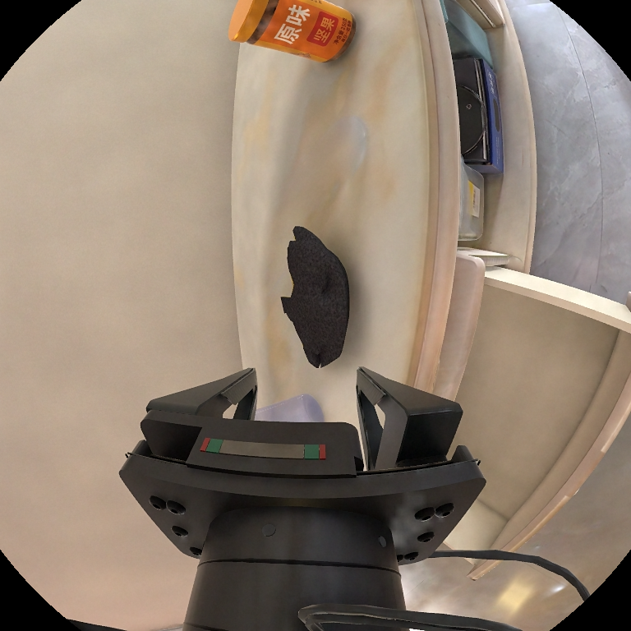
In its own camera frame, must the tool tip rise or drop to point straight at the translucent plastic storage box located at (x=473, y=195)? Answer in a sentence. It has to go up to point at the translucent plastic storage box located at (x=473, y=195).
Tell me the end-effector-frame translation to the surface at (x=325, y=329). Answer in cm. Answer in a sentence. The TCP reaches the surface at (x=325, y=329) after a tool-frame translation of 1.5 cm right, 1.1 cm down and 10.6 cm forward.
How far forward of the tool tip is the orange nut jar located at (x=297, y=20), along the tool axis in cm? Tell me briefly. 8.6 cm along the approach axis.
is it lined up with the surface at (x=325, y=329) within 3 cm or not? Yes
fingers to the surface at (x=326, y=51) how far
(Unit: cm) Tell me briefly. Close to 30.9 cm.
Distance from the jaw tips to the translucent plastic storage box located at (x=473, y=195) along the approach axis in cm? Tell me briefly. The translucent plastic storage box located at (x=473, y=195): 28.9 cm.
